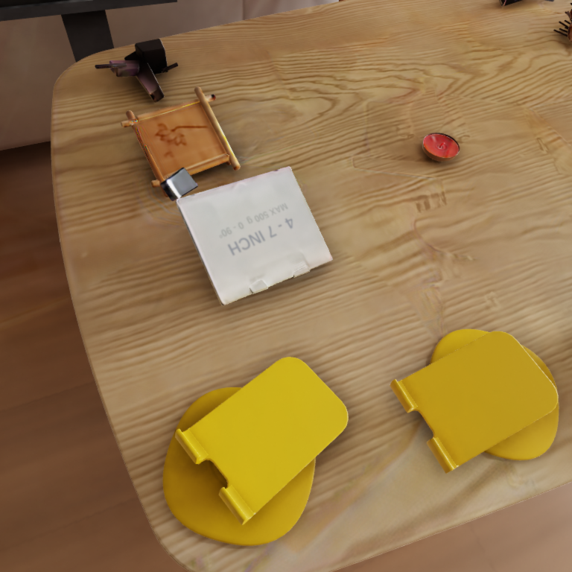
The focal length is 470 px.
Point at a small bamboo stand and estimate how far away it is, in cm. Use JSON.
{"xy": [159, 137], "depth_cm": 40.2}
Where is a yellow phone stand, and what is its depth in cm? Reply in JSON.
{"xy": [251, 489], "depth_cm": 24.8}
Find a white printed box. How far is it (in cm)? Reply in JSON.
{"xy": [249, 249], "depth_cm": 32.4}
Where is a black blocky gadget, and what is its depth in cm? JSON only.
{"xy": [156, 59], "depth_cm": 46.6}
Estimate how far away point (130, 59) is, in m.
0.470
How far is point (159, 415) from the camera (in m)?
0.292
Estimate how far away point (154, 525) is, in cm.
25.9
